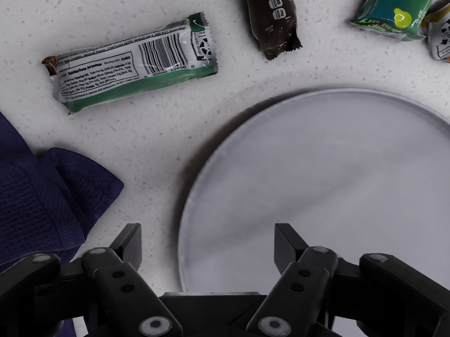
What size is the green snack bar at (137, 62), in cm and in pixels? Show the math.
Actual size ≈ 13.5 cm
Opposite edges: (53, 88), (212, 41)
Apparent size = √((212 - 53)² + (88 - 41)²) = 166 px
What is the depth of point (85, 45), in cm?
24.9
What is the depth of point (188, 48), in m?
0.227
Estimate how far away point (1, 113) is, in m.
0.254
